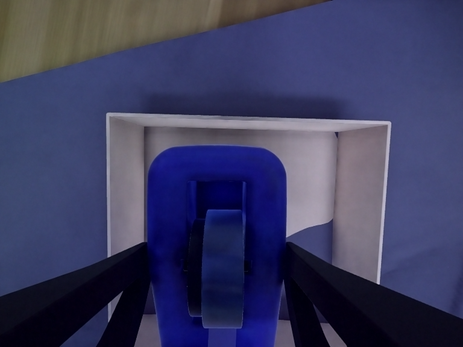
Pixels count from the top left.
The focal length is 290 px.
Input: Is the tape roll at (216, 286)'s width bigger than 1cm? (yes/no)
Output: Yes
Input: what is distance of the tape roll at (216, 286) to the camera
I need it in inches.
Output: 3.4in or so.
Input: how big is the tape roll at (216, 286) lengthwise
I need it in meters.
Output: I'd put the tape roll at (216, 286) at 0.038m.
